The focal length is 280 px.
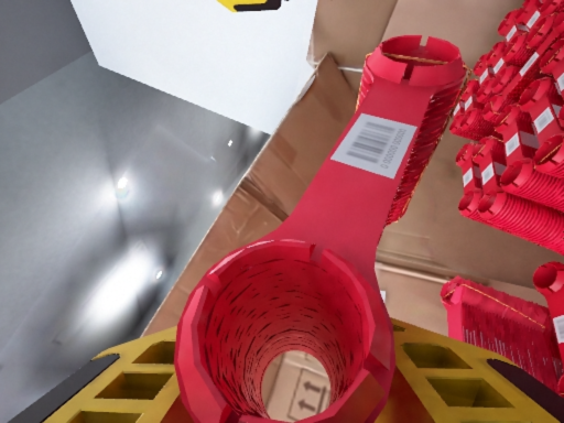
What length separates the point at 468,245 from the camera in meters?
0.475

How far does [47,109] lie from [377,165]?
2.005 metres

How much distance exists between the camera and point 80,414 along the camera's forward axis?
0.047 m

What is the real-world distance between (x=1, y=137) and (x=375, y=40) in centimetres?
173.5

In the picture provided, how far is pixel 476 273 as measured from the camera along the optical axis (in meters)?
0.442

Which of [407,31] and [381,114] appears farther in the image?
[407,31]

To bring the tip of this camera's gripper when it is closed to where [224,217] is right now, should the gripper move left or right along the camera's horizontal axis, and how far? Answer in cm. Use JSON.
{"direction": "left", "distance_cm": 9.0}

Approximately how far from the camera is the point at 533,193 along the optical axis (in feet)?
0.895

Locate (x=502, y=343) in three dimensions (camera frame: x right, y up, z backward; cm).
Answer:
(21.0, -12.5, -26.5)

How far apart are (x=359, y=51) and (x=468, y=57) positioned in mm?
253

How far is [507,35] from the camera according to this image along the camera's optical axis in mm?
444

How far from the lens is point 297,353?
0.409 metres

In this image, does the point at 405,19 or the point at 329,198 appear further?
the point at 405,19

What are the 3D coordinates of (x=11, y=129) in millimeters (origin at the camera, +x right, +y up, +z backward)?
(-1347, 409, -1384)

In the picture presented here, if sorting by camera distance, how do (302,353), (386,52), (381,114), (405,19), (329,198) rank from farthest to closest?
(405,19)
(302,353)
(386,52)
(381,114)
(329,198)

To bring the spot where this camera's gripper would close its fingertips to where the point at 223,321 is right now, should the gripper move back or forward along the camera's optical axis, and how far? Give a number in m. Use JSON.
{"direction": "back", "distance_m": 0.035}

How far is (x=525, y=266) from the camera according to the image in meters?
0.436

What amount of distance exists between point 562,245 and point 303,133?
1.414ft

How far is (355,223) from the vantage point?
2.44 inches

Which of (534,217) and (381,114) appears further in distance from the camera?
(534,217)

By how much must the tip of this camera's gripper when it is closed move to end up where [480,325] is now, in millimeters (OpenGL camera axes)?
(191, -75, -182)

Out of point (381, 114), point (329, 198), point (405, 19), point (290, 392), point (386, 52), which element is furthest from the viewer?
point (405, 19)

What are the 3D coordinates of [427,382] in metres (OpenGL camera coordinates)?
(0.028, -0.033, -0.053)

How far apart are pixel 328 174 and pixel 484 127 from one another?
0.495 m

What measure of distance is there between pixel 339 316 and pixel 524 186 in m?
0.306

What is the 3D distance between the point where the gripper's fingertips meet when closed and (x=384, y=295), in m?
0.384

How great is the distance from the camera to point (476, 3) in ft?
1.933
